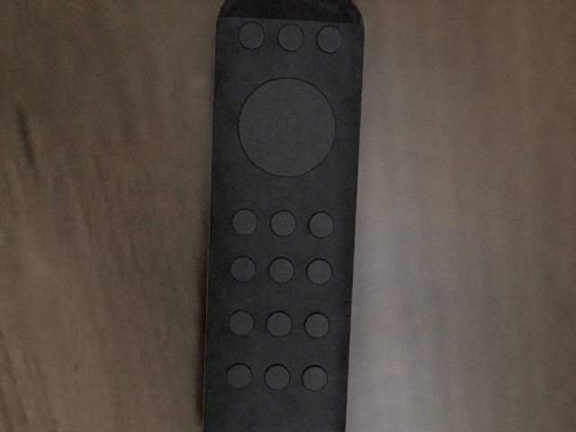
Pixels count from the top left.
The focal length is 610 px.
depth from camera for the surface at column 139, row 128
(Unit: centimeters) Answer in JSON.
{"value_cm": 18.5}
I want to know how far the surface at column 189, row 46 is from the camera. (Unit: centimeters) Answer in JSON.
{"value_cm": 18.4}
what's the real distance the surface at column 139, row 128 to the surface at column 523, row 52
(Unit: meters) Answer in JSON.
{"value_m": 0.119}
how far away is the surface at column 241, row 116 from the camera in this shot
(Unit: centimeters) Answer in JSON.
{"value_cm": 16.4}
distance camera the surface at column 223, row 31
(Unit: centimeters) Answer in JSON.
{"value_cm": 16.4}
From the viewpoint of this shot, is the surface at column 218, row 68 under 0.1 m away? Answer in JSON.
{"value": false}
